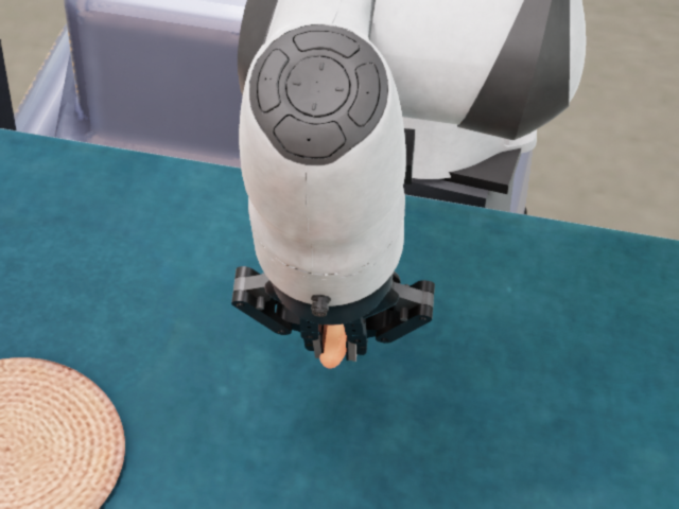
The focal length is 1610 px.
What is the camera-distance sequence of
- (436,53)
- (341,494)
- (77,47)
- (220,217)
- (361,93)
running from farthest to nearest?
(77,47) > (220,217) > (341,494) > (436,53) > (361,93)

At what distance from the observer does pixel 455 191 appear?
1286 mm

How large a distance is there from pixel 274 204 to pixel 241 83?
84 millimetres

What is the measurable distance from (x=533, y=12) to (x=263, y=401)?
15.87 inches

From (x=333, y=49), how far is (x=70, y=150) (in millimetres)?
560

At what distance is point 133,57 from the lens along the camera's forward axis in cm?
144.9

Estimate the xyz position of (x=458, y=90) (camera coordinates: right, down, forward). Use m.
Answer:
(0.063, -0.087, 0.857)

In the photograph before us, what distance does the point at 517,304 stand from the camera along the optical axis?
47.21 inches

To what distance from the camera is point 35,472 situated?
1.08m

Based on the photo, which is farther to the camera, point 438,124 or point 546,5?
point 438,124

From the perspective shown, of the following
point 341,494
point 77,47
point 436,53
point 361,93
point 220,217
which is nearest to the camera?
point 361,93

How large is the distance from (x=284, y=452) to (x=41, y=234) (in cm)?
28.2

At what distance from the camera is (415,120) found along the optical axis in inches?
49.59

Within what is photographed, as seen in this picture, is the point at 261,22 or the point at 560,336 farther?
the point at 560,336

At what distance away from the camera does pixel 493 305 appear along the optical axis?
1.20 meters

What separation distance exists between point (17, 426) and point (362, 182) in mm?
409

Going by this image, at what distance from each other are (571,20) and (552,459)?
0.36 m

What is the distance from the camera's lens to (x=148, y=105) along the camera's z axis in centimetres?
148.6

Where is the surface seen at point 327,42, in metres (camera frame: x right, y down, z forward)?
(-0.006, -0.105, 0.797)

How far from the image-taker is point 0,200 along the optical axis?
1.27 m

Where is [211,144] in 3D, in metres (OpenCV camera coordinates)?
(-0.119, -0.102, 1.504)

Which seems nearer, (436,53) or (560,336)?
(436,53)

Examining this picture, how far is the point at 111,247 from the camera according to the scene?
4.053ft
